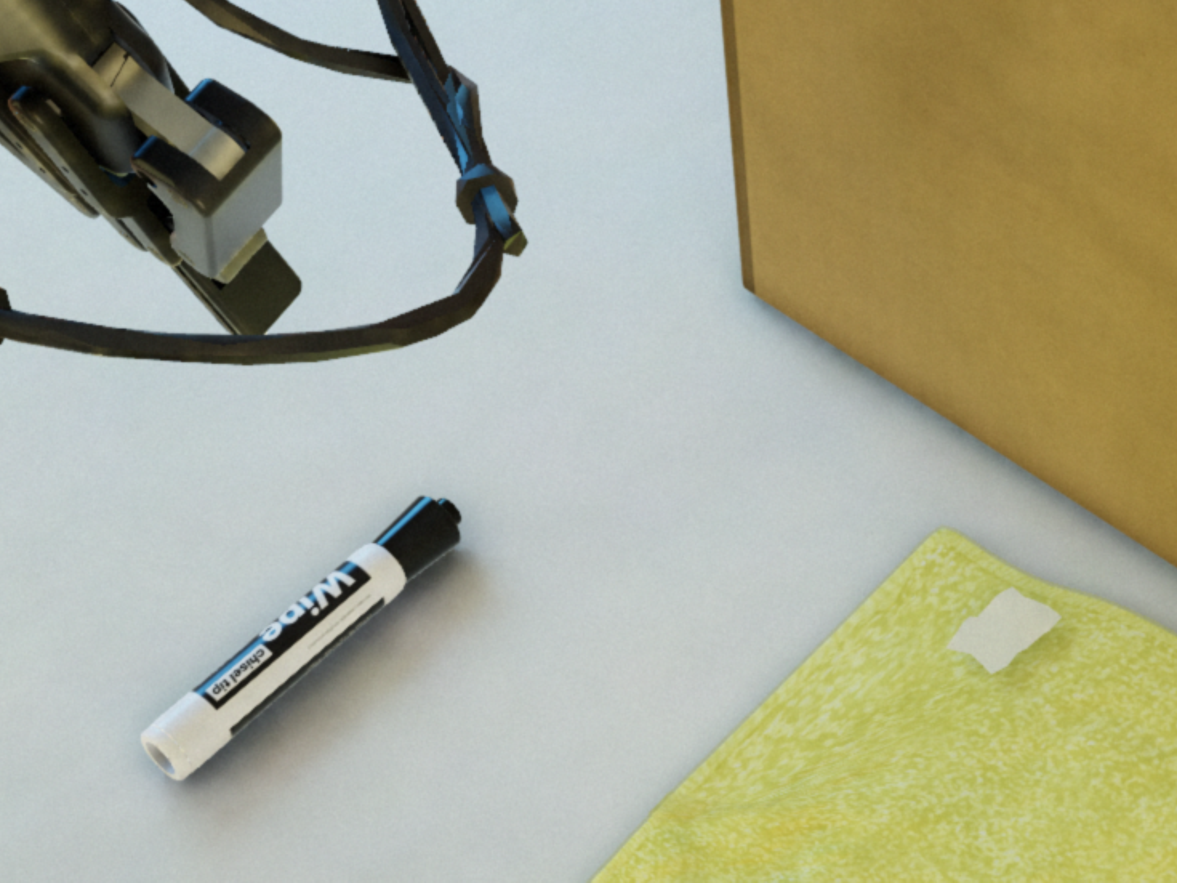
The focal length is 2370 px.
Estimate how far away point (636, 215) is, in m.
0.855
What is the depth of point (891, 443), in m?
0.776
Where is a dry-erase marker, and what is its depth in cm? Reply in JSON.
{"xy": [292, 633], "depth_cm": 70.9}
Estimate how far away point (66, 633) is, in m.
0.737
